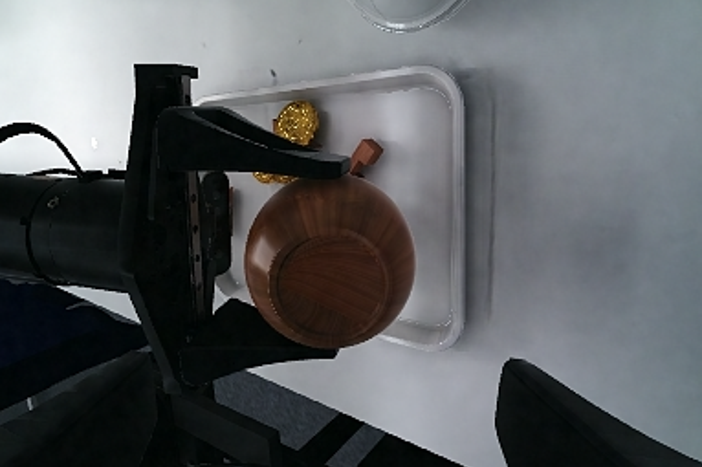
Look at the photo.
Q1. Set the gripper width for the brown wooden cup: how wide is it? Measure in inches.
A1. 2.7 in.

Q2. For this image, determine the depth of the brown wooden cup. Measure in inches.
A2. 6.7 in.

